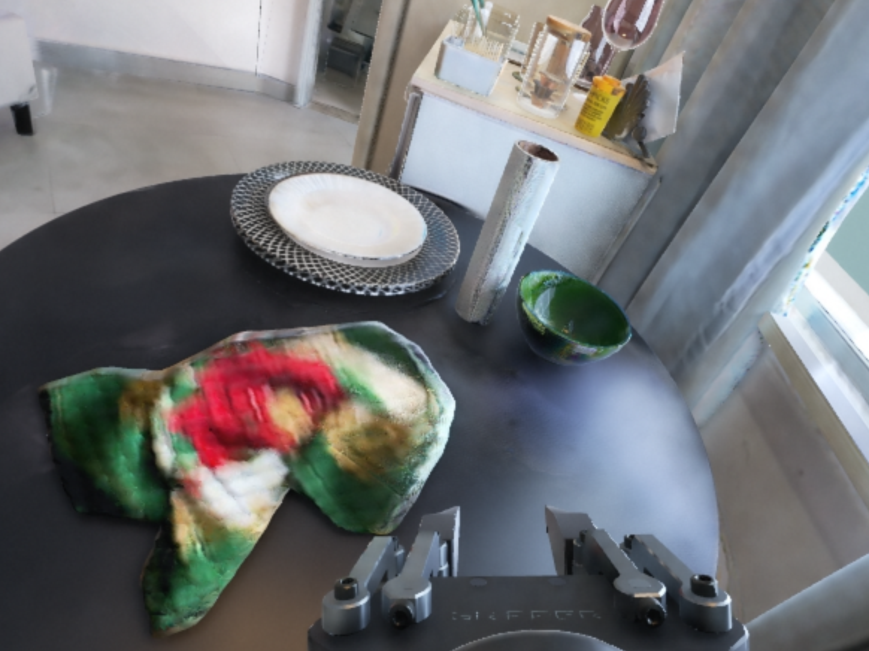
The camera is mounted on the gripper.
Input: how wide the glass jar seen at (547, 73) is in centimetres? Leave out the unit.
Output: 6.5
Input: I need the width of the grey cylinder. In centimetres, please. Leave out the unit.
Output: 4.7
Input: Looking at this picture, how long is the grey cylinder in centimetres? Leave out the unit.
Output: 20.5
